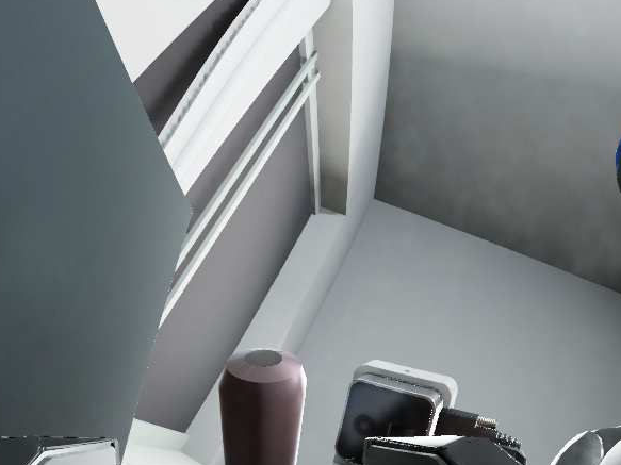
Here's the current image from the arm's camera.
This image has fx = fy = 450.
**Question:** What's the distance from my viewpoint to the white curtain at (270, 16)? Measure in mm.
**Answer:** The depth is 913 millimeters.

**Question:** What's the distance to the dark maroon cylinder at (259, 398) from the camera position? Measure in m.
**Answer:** 0.08 meters from the camera.

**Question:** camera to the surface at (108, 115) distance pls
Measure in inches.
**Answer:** About 12 inches.

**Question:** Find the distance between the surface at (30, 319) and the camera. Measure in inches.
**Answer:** Looks like 9 inches.

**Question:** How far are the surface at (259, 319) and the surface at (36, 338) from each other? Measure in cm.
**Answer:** Somewhere around 182 centimeters.

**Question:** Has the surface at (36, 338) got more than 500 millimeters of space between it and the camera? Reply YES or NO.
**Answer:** NO

